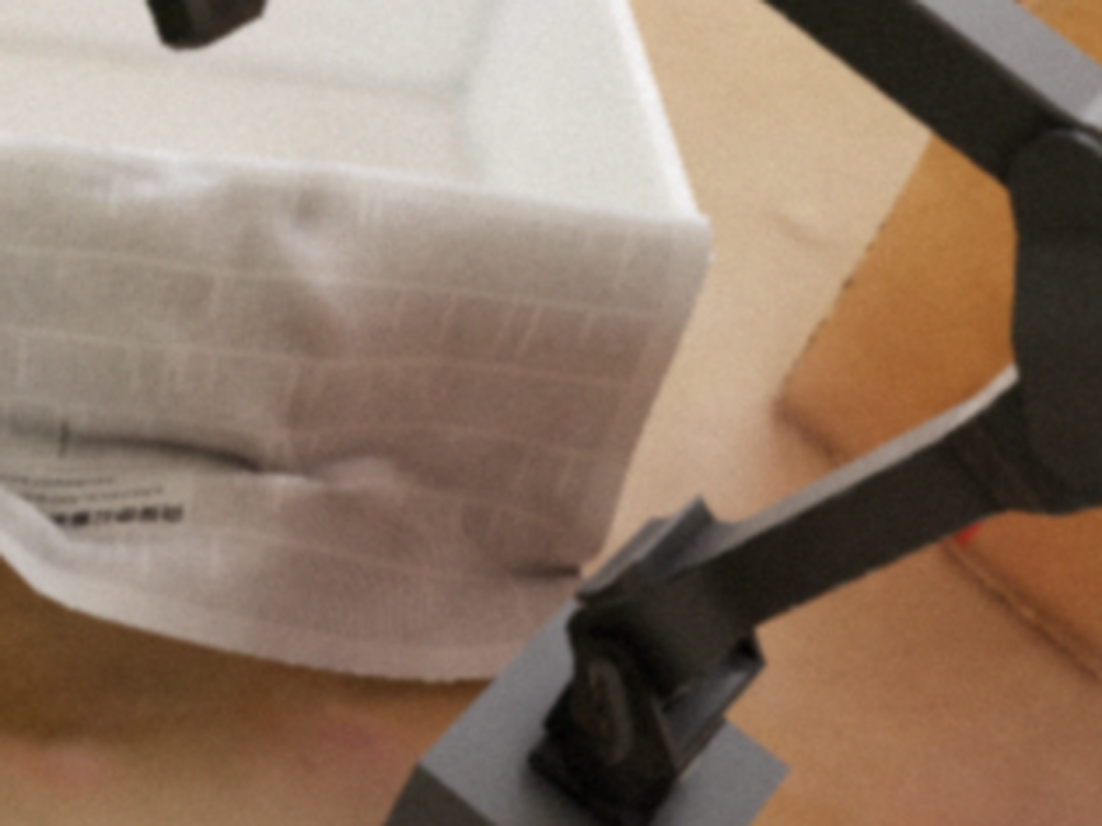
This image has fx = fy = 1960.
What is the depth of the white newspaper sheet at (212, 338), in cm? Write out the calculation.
Physical size ≈ 25.9 cm
Edge pixels: (170, 636), (238, 158)
Size in pixels = √((238 - 170)² + (636 - 158)²) = 483 px
Distance = focal length × physical size / size in pixels = 1960 × 25.9 / 483 = 105.1 cm
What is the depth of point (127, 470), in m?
1.101
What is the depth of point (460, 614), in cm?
120.2
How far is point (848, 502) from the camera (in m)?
0.755
